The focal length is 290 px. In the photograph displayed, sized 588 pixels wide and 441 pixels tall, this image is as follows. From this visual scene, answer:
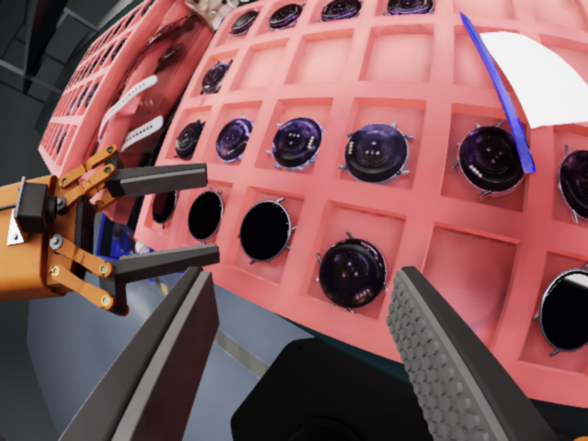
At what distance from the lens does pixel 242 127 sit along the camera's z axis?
239mm

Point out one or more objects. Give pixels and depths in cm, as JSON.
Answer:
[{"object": "red tray", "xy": [83, 125], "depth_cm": 27.9}, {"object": "white tissue", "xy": [544, 78], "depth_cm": 11.5}]

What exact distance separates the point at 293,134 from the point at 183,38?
0.278 meters

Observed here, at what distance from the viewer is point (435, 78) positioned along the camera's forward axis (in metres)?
0.159

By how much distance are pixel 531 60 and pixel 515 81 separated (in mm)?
25

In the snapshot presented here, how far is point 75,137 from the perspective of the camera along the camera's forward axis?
27.6 cm

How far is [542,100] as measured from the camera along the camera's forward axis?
11.6cm

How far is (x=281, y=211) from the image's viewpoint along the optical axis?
19.7cm

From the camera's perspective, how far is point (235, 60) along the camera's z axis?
0.894 ft

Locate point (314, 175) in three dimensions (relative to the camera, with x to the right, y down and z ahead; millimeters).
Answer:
(14, -30, 190)

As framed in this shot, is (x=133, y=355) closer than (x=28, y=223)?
Yes

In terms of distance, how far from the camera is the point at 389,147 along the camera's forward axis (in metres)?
0.168

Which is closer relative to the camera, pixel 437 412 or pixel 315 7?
pixel 437 412

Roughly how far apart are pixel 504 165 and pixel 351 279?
11.1 cm

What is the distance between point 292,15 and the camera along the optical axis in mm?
252

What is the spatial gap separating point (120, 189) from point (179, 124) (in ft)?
0.465

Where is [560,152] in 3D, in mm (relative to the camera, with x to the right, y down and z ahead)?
(162, -41, 118)

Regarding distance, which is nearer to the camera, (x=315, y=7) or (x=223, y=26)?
(x=315, y=7)
